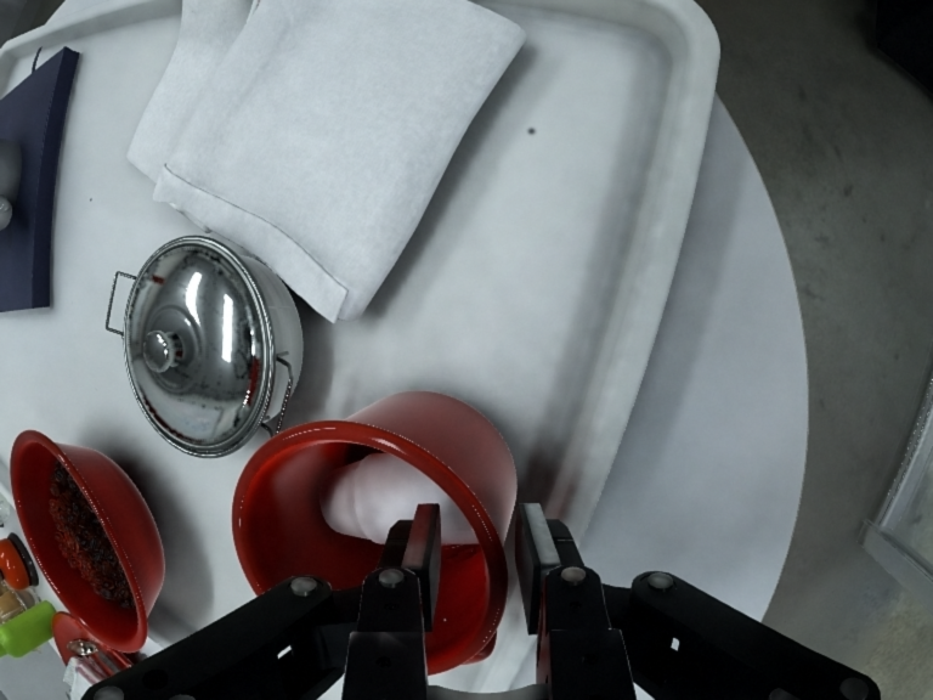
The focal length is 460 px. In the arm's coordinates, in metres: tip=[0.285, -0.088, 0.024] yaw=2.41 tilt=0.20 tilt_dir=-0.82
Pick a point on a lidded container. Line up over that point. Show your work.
Lidded container: at (278, 325)
Spot straight below the gripper: (502, 467)
Error right in the image ≈ -0.091 m
Error up in the image ≈ 0.061 m
Image right, in the arm's axes = (cos(yaw), sin(yaw)) = (cos(2.41), sin(2.41)) = (-0.744, 0.668)
Image up, in the arm's axes = (-sin(yaw), cos(yaw)) = (-0.668, -0.744)
Move = error right * image right + error up * image up = -0.091 * (-0.744, 0.668) + 0.061 * (-0.668, -0.744) = (0.027, -0.106) m
Target = tip + move = (0.285, -0.088) + (0.027, -0.106) = (0.312, -0.194) m
Distance to move = sqrt(0.027^2 + (-0.106)^2) = 0.109 m
Lined up already (within 0.02 m)? 0.109 >= 0.02, so no
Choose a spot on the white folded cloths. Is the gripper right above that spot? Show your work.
White folded cloths: at (337, 109)
Spot straight below the gripper: (502, 467)
Error right in the image ≈ -0.065 m
Error up in the image ≈ 0.150 m
Image right, in the arm's axes = (cos(yaw), sin(yaw)) = (cos(2.41), sin(2.41)) = (-0.744, 0.668)
Image up, in the arm's axes = (-sin(yaw), cos(yaw)) = (-0.668, -0.744)
Move = error right * image right + error up * image up = -0.065 * (-0.744, 0.668) + 0.150 * (-0.668, -0.744) = (-0.052, -0.155) m
Target = tip + move = (0.285, -0.088) + (-0.052, -0.155) = (0.233, -0.243) m
Distance to move = sqrt((-0.052)^2 + (-0.155)^2) = 0.163 m
Lined up (within 0.02 m)? 0.163 >= 0.02, so no
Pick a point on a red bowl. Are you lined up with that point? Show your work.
Red bowl: at (119, 625)
Spot straight below the gripper: (502, 467)
Error right in the image ≈ -0.261 m
Error up in the image ≈ -0.148 m
Image right, in the arm's axes = (cos(yaw), sin(yaw)) = (cos(2.41), sin(2.41)) = (-0.744, 0.668)
Image up, in the arm's axes = (-sin(yaw), cos(yaw)) = (-0.668, -0.744)
Move = error right * image right + error up * image up = -0.261 * (-0.744, 0.668) + (-0.148) * (-0.668, -0.744) = (0.293, -0.064) m
Target = tip + move = (0.285, -0.088) + (0.293, -0.064) = (0.578, -0.152) m
Distance to move = sqrt(0.293^2 + (-0.064)^2) = 0.300 m
Lined up (within 0.02 m)? 0.300 >= 0.02, so no
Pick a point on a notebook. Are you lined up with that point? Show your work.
Notebook: at (34, 122)
Spot straight below the gripper: (502, 467)
Error right in the image ≈ -0.366 m
Error up in the image ≈ 0.228 m
Image right, in the arm's axes = (cos(yaw), sin(yaw)) = (cos(2.41), sin(2.41)) = (-0.744, 0.668)
Image up, in the arm's axes = (-sin(yaw), cos(yaw)) = (-0.668, -0.744)
Move = error right * image right + error up * image up = -0.366 * (-0.744, 0.668) + 0.228 * (-0.668, -0.744) = (0.120, -0.414) m
Target = tip + move = (0.285, -0.088) + (0.120, -0.414) = (0.405, -0.502) m
Distance to move = sqrt(0.120^2 + (-0.414)^2) = 0.431 m
Lined up (within 0.02 m)? 0.431 >= 0.02, so no
